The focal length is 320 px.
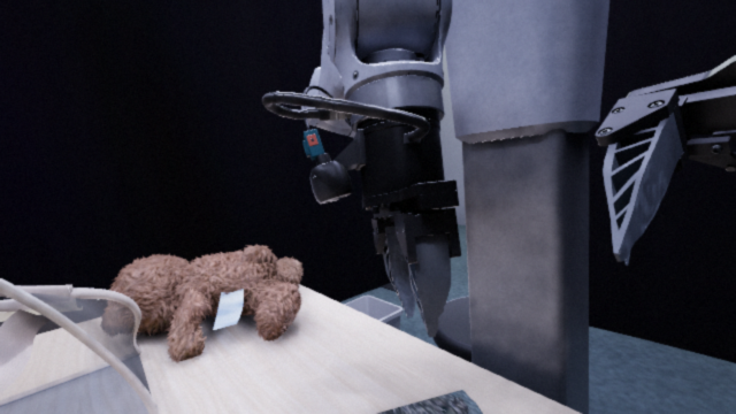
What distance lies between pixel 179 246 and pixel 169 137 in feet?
1.612

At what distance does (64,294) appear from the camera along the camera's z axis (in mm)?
372

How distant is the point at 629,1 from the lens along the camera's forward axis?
1.316 meters

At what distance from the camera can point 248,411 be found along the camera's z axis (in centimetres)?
34.9

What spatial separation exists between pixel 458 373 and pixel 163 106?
1.564 m

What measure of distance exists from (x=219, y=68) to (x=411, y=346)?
1557 mm

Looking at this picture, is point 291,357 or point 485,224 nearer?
point 485,224

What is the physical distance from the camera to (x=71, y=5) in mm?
1255

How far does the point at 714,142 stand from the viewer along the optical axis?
148 millimetres

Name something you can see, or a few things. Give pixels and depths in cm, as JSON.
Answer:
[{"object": "brown teddy bear", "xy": [231, 285], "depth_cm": 52.7}]

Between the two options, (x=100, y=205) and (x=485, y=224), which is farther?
(x=100, y=205)

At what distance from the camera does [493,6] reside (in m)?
0.342

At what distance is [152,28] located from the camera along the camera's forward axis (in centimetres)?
136.8

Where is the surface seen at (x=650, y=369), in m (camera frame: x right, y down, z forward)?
(1.093, 0.630, 1.251)

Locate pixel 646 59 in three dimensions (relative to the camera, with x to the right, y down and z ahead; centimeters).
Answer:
(113.5, -60.2, 131.6)

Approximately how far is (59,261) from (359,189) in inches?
59.60

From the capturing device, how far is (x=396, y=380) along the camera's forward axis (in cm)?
38.1

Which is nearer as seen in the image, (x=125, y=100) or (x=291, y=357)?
(x=291, y=357)
